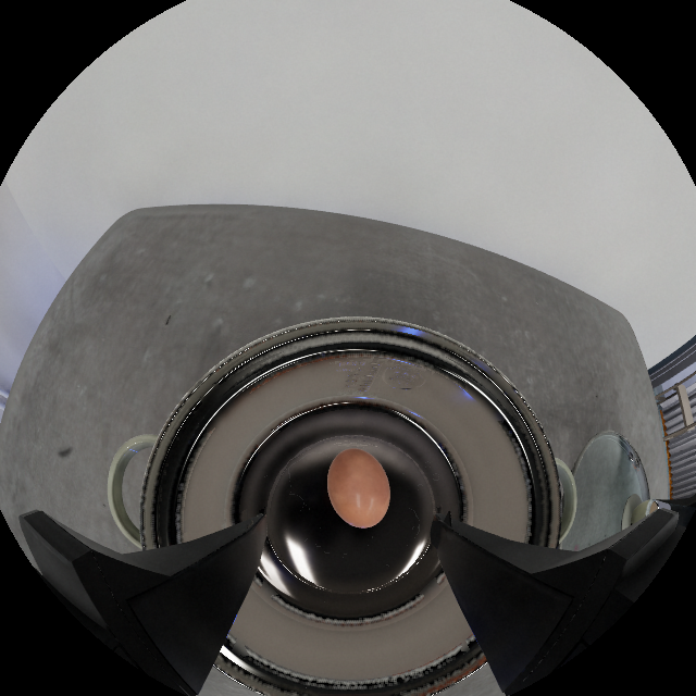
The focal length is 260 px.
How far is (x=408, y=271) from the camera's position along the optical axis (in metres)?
0.374

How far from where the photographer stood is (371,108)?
0.862 ft

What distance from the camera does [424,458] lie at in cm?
20.1

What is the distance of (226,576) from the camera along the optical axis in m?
0.049

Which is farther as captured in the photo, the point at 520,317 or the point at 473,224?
the point at 473,224

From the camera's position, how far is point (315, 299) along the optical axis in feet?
1.069

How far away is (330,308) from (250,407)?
0.197m

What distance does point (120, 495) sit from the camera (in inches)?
3.79

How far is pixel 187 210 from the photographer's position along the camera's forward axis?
407 millimetres

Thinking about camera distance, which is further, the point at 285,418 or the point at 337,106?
the point at 337,106

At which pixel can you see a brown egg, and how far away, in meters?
(369, 495), 0.145 meters

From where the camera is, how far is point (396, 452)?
0.655 feet

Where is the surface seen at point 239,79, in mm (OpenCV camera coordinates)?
(-158, -391, 218)

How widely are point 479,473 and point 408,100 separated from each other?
17.50 inches

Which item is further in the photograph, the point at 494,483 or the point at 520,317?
the point at 520,317

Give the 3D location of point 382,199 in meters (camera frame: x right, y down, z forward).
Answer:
(0.058, -0.253, 0.400)

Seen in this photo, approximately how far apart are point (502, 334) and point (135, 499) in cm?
50.6

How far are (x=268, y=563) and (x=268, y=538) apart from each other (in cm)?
2.1
